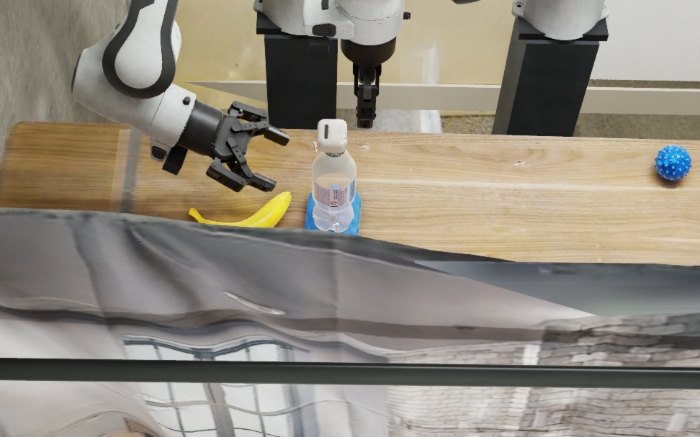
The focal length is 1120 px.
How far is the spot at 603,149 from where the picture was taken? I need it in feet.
6.5 ft
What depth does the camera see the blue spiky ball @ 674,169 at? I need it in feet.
6.3 ft
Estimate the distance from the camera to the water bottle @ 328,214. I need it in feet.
5.9 ft
